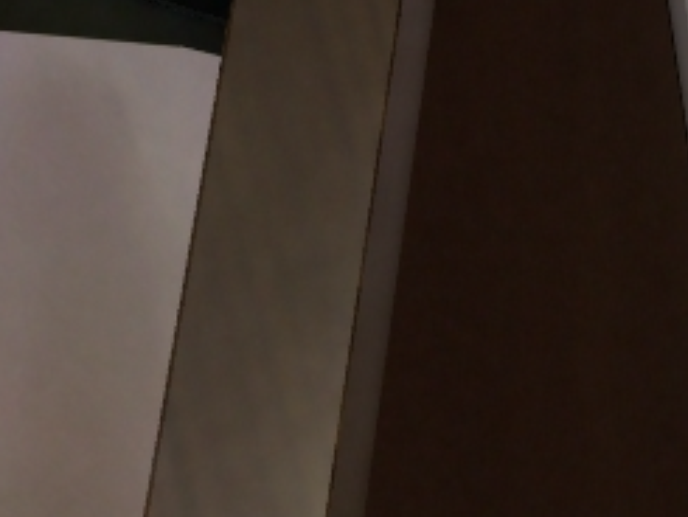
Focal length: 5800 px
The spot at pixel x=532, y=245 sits 68.0 centimetres from the camera.
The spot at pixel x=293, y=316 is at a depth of 56.5 centimetres.
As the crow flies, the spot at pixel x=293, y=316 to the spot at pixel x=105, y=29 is 5.8 centimetres.
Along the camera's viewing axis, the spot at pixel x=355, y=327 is 56.3 centimetres out.
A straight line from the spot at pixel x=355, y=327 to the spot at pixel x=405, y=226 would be 3.3 centimetres long.
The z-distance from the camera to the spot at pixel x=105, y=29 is 61.0 centimetres.
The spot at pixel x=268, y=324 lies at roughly 56.5 centimetres from the camera.
